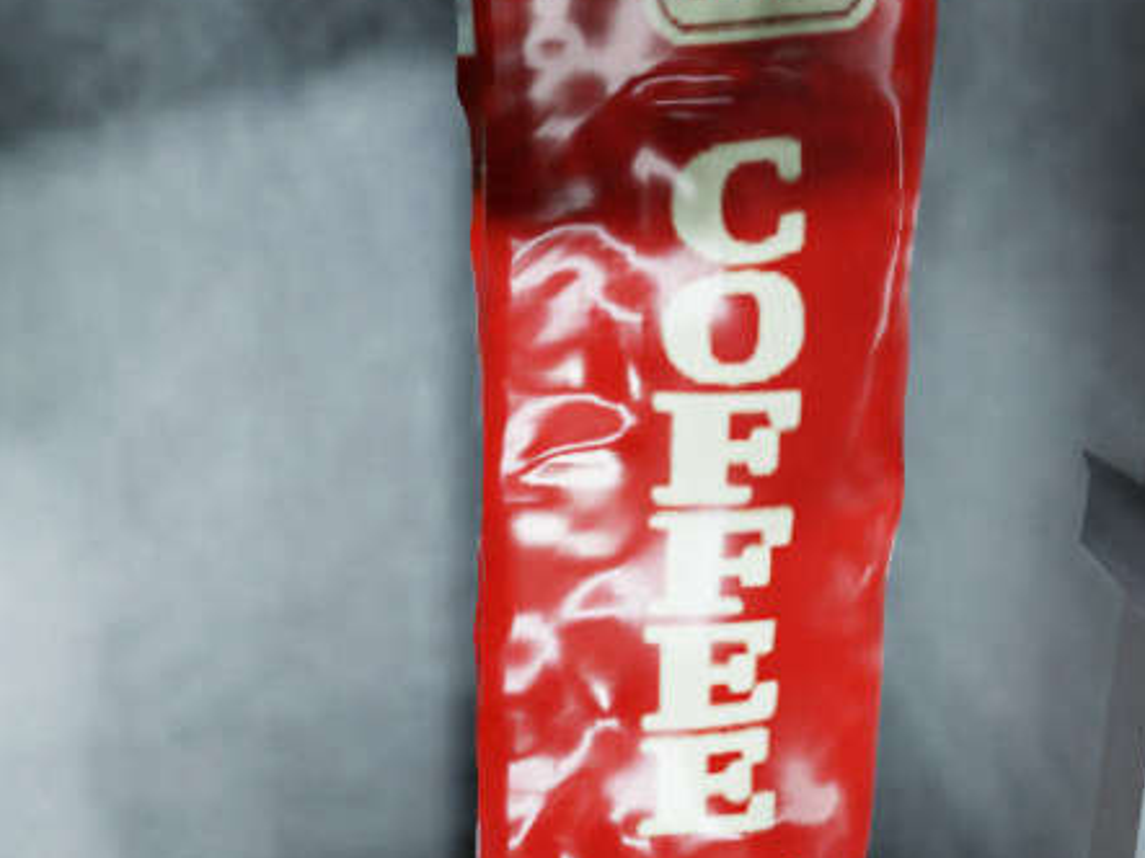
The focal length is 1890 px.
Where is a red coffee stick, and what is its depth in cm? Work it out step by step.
Pixel: (639, 226)
Endpoints: (470, 262), (912, 262)
Apparent size = 912 - 470 = 442 px
Real size ≈ 2.7 cm
Distance = focal length · real size / apparent size = 1890 · 2.7 / 442 = 11.5 cm
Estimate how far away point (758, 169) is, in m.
0.114
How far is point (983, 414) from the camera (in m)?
0.135
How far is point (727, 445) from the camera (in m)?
0.119
